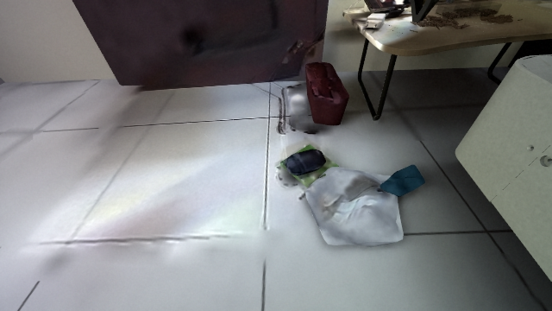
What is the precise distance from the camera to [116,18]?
76.6cm

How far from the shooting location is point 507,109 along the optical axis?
342mm

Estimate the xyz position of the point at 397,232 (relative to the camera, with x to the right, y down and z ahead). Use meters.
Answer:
(0.217, 0.138, 0.390)

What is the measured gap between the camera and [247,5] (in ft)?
2.311

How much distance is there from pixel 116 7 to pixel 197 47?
276mm

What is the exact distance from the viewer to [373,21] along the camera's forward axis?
51.0 centimetres

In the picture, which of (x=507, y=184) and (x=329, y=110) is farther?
(x=329, y=110)

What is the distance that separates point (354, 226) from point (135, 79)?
1.012 m

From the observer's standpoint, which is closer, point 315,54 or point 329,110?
point 329,110

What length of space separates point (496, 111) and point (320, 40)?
1.816ft

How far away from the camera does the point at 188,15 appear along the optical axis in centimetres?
74.0

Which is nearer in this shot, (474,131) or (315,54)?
(474,131)

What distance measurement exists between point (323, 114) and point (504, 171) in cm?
38.3

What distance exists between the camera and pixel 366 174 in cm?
48.7

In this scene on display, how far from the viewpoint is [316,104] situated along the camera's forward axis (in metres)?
0.598

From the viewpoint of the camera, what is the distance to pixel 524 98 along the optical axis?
316 millimetres

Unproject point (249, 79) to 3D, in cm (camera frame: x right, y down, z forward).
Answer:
(-10.6, -30.7, 87.8)
